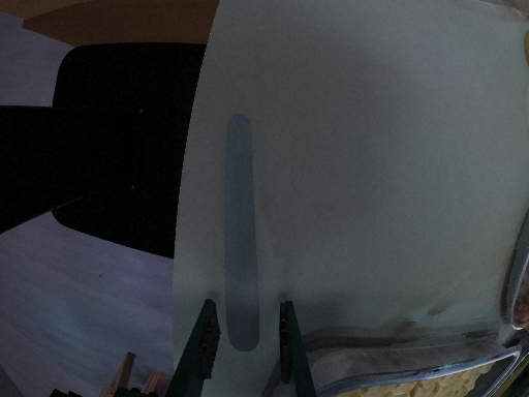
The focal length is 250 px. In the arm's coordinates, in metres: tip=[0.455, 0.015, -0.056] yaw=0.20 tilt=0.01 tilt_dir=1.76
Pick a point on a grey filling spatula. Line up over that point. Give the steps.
Grey filling spatula: at (243, 240)
Going straight down, the gripper lands at: (250, 305)
Offset right in the picture ≈ -0.003 m
Offset up in the picture ≈ 0.047 m
Picture right, in the arm's axes = (cos(yaw), sin(yaw)) = (cos(0.20), sin(0.20)) = (0.980, 0.199)
Picture up, in the arm's axes = (-sin(yaw), cos(yaw)) = (-0.199, 0.980)
Move = offset right * picture right + offset up * picture up = -0.003 * (0.980, 0.199) + 0.047 * (-0.199, 0.980) = (-0.012, 0.045) m
New position = tip + move = (0.455, 0.015) + (-0.012, 0.045) = (0.443, 0.060) m
Length of the move = sqrt((-0.012)^2 + 0.045^2) = 0.047 m
Lined up before moving (within 0.02 m)? 0.047 >= 0.02, so no
